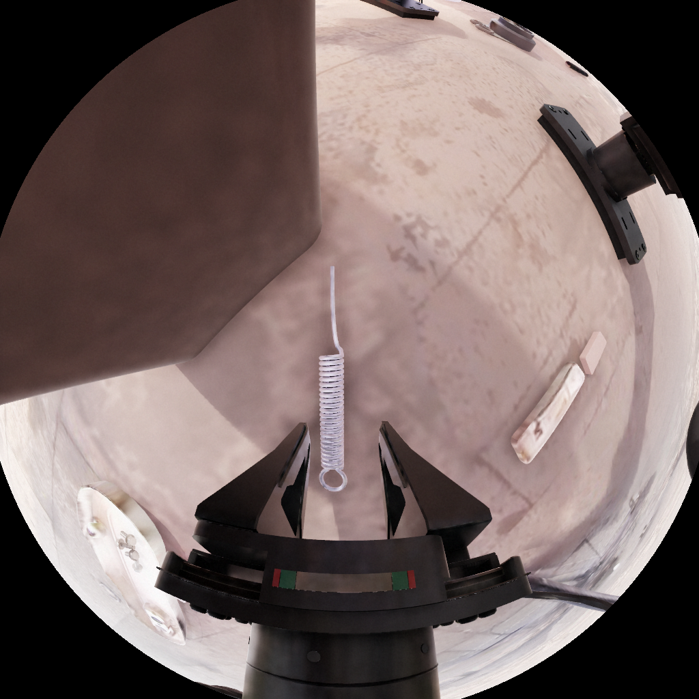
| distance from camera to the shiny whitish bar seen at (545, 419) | 13.9cm |
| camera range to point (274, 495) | 7.1cm |
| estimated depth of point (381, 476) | 11.9cm |
